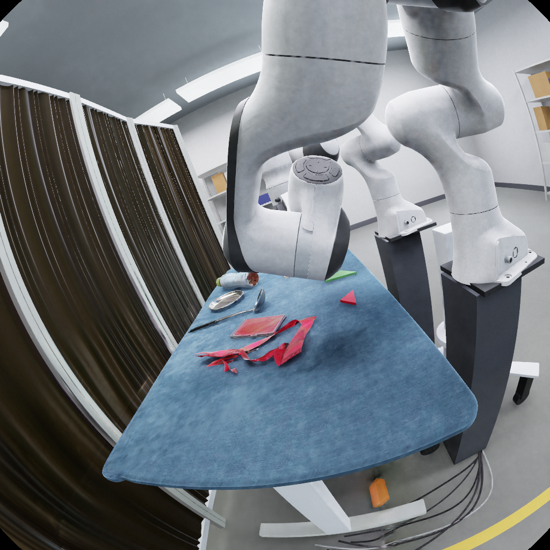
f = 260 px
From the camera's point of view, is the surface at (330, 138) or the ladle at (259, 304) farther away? Between the surface at (330, 138) and the ladle at (259, 304), the one that lies farther from the camera is the ladle at (259, 304).
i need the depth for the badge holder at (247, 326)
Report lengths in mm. The camera sees the badge holder at (247, 326) at a depth of 636 millimeters.
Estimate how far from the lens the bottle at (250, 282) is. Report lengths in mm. The distance between the lens and the bottle at (250, 282) is 926 millimeters.
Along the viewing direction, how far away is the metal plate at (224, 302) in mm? From the viewpoint of this photo, the metal plate at (224, 302) is 911 millimeters away.
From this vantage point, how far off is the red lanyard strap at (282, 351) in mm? The camera sees the red lanyard strap at (282, 351) at a depth of 478 millimeters.
